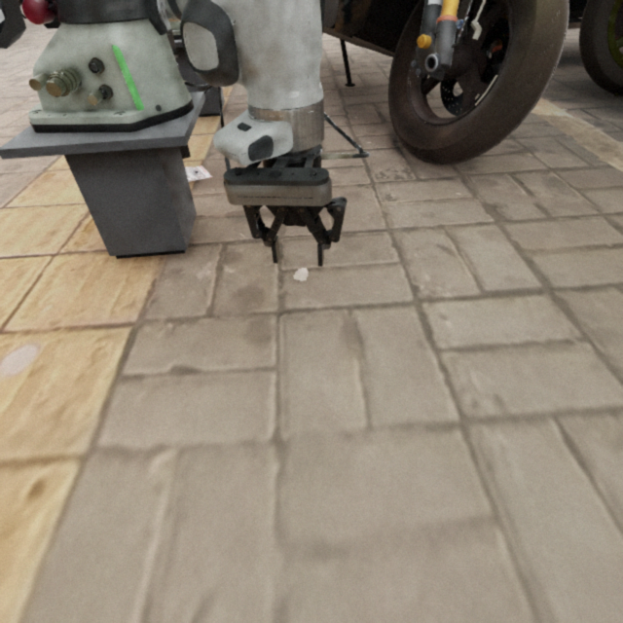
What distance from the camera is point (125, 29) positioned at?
1.631 ft

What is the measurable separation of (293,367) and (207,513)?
18.7cm

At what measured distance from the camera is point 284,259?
671mm

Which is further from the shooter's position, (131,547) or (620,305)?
(620,305)

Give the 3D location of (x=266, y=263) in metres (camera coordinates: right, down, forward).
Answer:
(-0.075, -0.080, 0.664)

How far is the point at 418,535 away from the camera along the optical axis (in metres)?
0.35

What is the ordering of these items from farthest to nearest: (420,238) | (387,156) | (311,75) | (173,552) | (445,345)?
(387,156), (420,238), (445,345), (311,75), (173,552)

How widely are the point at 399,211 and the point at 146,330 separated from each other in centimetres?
50.8

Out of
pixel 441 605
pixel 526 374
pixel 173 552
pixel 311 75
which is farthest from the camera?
pixel 526 374

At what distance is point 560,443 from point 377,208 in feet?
1.72

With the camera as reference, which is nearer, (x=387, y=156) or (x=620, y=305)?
(x=620, y=305)

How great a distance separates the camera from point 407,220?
751 millimetres

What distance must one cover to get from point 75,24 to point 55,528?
1.867 feet

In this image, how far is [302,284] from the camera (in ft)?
2.03

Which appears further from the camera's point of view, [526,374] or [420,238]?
[420,238]

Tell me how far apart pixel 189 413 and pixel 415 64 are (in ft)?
2.70

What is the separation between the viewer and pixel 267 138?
43.5 centimetres

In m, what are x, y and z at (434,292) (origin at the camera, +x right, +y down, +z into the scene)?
(0.182, -0.028, 0.592)

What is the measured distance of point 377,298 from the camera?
0.59 m

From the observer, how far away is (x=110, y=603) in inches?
12.61

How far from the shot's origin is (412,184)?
864 mm

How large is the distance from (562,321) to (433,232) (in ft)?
0.87

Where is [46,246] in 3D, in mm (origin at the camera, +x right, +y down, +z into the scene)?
(-484, -118, 731)
